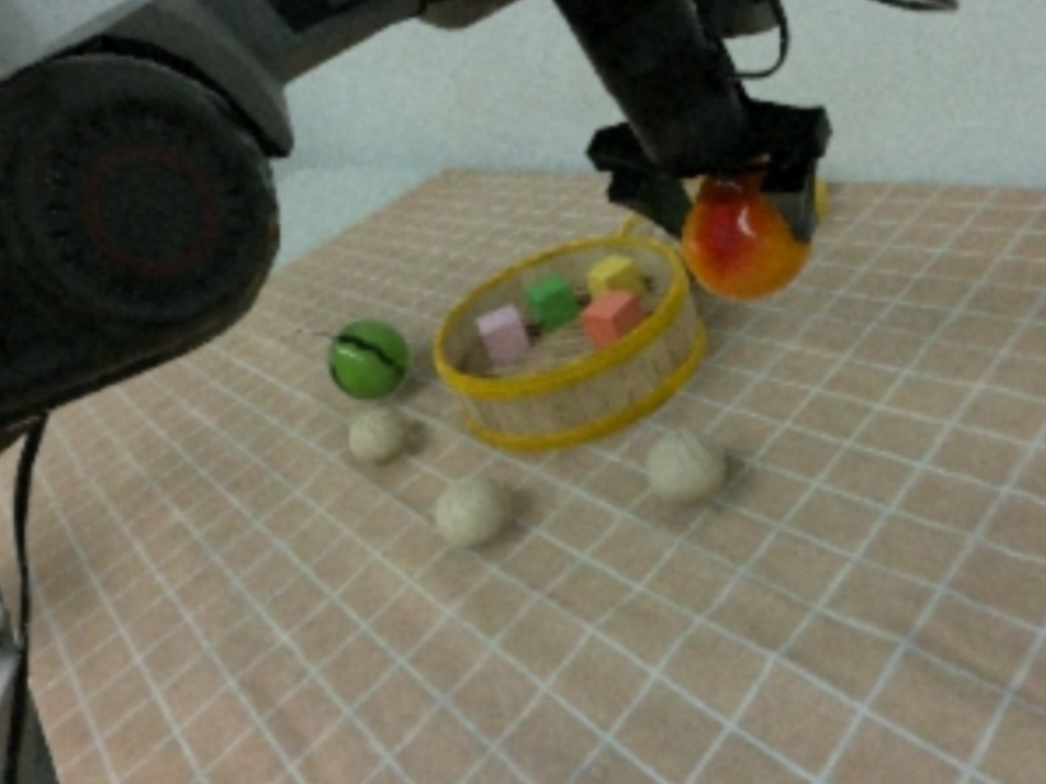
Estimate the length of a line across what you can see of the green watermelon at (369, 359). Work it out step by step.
Actual span ≈ 7.5 cm
Edges: (329, 373), (409, 346)
Span in pixels = √((409 - 329)² + (373 - 346)²) = 84 px
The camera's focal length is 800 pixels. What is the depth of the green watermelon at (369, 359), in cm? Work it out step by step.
Distance = focal length × actual span / span in pixels = 800 × 7.5 / 84 = 71.4 cm
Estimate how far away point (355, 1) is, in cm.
23.8
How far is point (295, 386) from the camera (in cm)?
85.3
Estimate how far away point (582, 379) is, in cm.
57.9
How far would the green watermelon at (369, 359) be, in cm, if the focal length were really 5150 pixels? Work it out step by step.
Distance = focal length × actual span / span in pixels = 5150 × 7.5 / 84 = 459.8 cm
